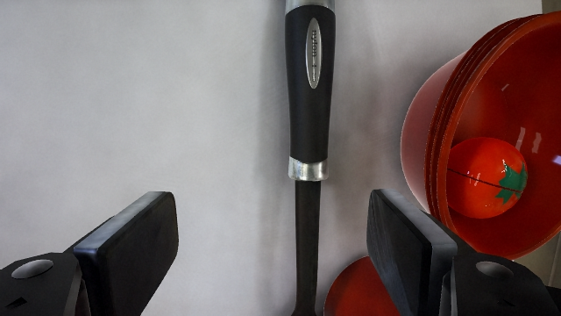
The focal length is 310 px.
How far are the gripper fingertips from the toy tomato, in cm? Reply in plain English.

That's about 17.3 centimeters.

Looking down from my wrist, is the black cooking spoon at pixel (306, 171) off to my left?

no

By how much should the gripper move forward to bring its tips level with the black cooking spoon, in cm? Reply in plain English.

That'd be 7.8 centimeters.

I'm aiming for the spot at pixel (351, 174): left or right from here? Reply in plain English.

Right for the spot at pixel (351, 174).

The spot at pixel (351, 174) is how far from the camera, in cm? Reply in plain English.

About 23.1 centimeters from the camera.

Could you tell me the side and height adjustment to line the gripper up with the spot at pixel (24, 93), in cm? Reply in plain English.

11.9 centimeters left and 3.6 centimeters up, then it's aligned.

How far must the end effector move forward until its tips are level with the spot at pixel (24, 93), in cm? Reply in plain English.

About 5.6 centimeters, forward only.

Is the gripper's aim off the spot at pixel (336, 163) by no more than 2.7 centimeters?

no

